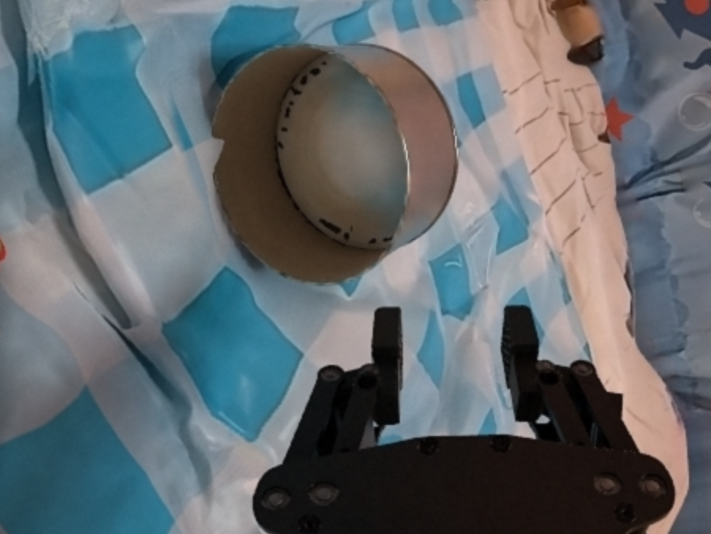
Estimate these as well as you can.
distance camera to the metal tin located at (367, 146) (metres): 0.259
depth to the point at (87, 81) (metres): 0.182
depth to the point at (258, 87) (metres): 0.249
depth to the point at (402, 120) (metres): 0.200
